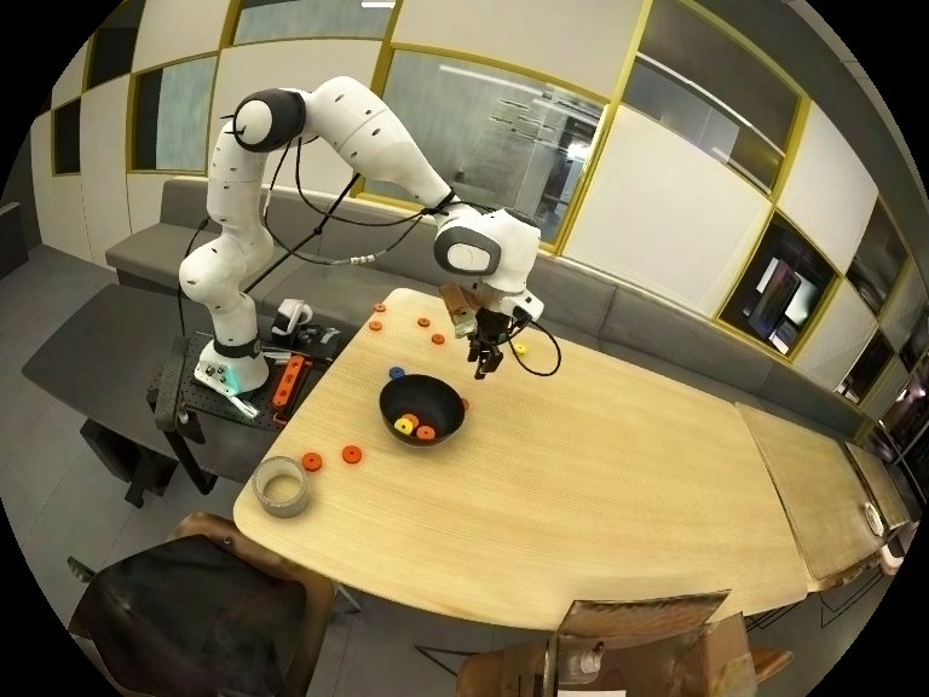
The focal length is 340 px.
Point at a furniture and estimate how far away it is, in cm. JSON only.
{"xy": [475, 679], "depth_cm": 46.2}
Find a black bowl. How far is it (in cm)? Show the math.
Position in the image: (436, 408)
Endpoints: (379, 410), (464, 410)
Span in pixels = 464 - 379 = 85 px
Actual span ~ 17.0 cm
Depth = focal length * actual span / span in pixels = 340 * 17.0 / 85 = 68.0 cm
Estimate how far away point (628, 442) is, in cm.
80.0
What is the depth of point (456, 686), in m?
0.446
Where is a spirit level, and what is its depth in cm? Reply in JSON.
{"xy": [293, 367], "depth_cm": 86.0}
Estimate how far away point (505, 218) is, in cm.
51.1
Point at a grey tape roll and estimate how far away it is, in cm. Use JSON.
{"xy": [273, 510], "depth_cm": 41.9}
